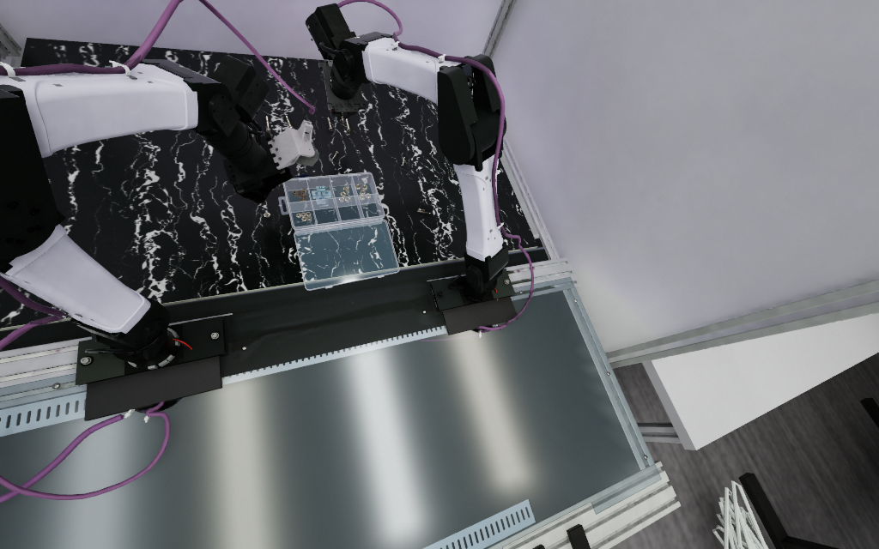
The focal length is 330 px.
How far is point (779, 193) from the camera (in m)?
0.50
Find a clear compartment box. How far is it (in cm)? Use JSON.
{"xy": [355, 229], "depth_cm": 74.3}
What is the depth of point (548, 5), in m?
0.86
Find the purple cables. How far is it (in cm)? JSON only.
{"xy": [40, 473], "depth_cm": 46.0}
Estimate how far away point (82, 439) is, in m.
0.49
